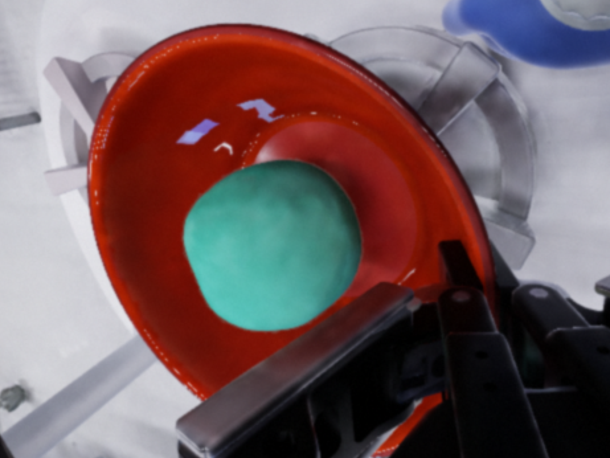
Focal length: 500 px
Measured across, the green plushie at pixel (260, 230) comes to 6.2 cm.
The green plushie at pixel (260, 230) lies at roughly 15.9 cm from the camera.
